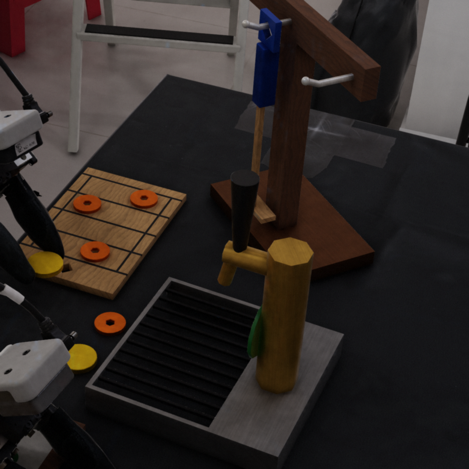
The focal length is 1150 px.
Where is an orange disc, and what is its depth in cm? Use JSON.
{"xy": [101, 320], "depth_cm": 95.1}
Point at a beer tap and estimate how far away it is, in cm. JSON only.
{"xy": [268, 385], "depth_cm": 86.3}
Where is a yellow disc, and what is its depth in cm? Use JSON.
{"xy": [42, 266], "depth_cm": 94.7}
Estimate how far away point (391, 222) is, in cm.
108.7
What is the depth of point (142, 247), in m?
1.024
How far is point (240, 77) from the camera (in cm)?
242.0
